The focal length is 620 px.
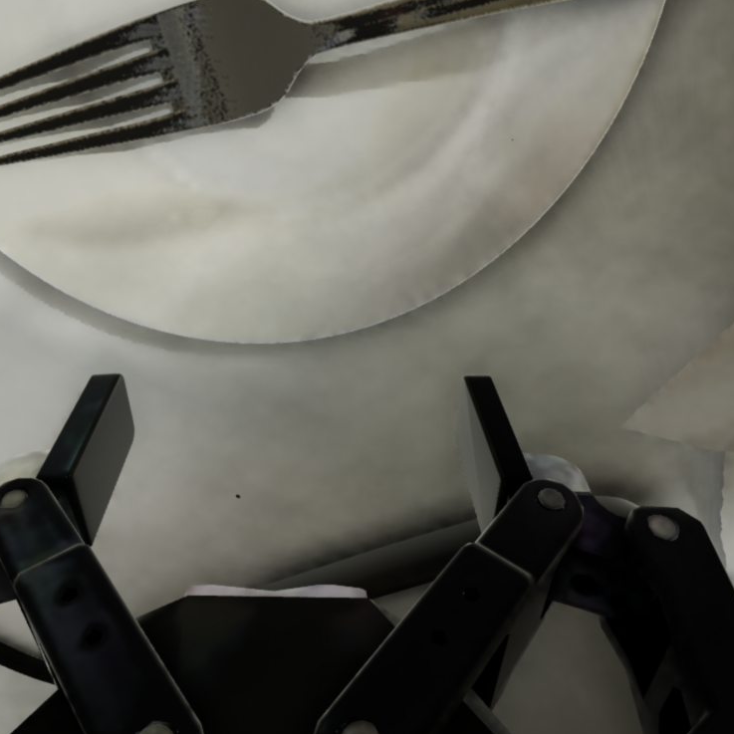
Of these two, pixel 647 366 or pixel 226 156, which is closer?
pixel 226 156

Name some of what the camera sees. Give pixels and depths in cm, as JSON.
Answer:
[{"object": "black power cord", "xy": [41, 669], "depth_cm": 26.5}]

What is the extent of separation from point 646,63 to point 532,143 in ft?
0.119

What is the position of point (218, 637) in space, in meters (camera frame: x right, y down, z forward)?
(-0.023, 0.041, 0.097)

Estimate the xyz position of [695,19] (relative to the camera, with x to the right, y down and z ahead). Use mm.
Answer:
(77, -82, 145)

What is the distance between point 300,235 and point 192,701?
10.8 cm

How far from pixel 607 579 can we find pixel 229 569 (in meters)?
0.164

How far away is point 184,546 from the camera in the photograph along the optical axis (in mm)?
235

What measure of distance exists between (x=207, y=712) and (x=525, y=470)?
7.3cm

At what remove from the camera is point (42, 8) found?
12.5 centimetres

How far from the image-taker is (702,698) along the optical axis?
94mm

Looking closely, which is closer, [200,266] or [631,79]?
[631,79]

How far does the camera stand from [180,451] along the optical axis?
0.207 metres

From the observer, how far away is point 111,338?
0.179 m

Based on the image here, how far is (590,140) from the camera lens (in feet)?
0.463

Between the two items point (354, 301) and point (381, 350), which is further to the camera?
point (381, 350)

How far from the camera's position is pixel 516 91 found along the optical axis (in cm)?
14.2

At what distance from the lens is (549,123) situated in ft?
0.466
